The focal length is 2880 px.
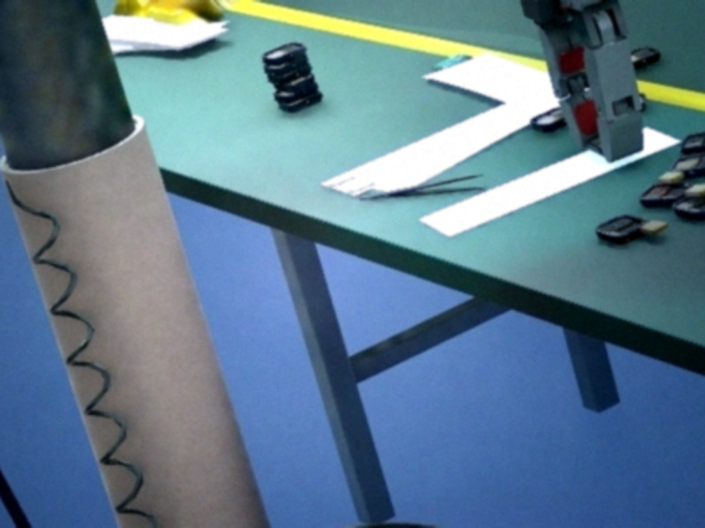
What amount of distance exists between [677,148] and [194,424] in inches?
24.63

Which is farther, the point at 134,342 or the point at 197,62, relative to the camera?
the point at 197,62

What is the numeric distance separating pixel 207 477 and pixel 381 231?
17.51 inches

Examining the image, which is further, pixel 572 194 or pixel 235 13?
pixel 235 13

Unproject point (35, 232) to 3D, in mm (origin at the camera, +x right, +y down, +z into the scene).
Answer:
(-323, -32, 2935)

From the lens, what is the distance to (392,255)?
2668mm

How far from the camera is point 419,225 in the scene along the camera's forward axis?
268.7 centimetres

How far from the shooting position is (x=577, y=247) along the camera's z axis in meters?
2.520

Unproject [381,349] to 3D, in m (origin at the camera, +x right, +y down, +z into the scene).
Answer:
(0.039, 0.116, 3.883)

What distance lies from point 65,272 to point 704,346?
896 mm

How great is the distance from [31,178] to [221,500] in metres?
0.405

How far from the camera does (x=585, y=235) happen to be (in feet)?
8.342

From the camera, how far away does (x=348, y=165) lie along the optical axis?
2.916m

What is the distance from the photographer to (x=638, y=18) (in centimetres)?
313.0

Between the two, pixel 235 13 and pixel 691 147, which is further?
pixel 235 13

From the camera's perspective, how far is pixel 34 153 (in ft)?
9.517

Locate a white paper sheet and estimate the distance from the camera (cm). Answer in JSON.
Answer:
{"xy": [479, 79], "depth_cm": 304.9}

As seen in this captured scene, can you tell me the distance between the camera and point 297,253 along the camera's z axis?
149.04 inches
